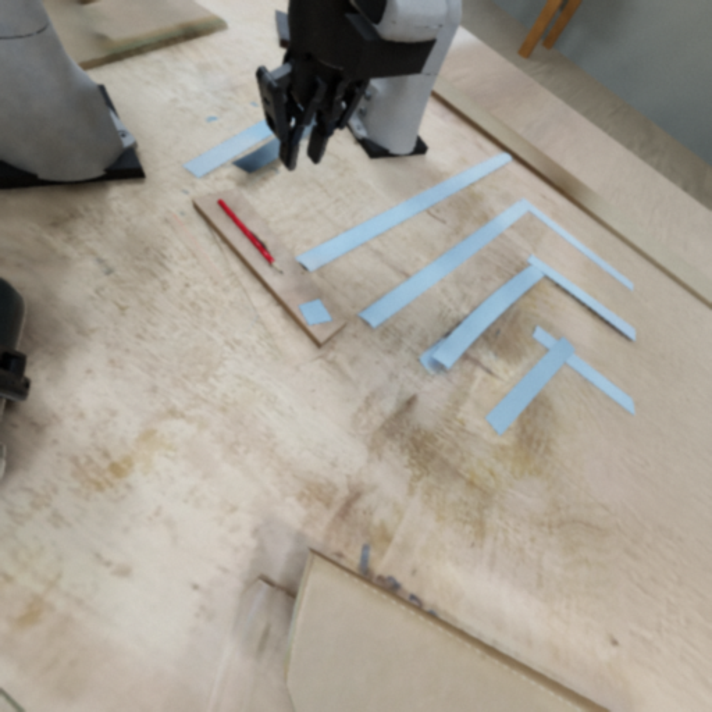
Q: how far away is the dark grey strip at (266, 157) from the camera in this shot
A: About 519 millimeters from the camera.
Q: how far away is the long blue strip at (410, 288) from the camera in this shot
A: About 510 millimeters from the camera.
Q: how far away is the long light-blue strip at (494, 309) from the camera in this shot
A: About 549 millimeters from the camera.
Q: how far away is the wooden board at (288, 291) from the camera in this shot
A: About 421 millimeters from the camera.
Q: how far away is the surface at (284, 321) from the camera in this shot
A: About 419 millimeters from the camera.
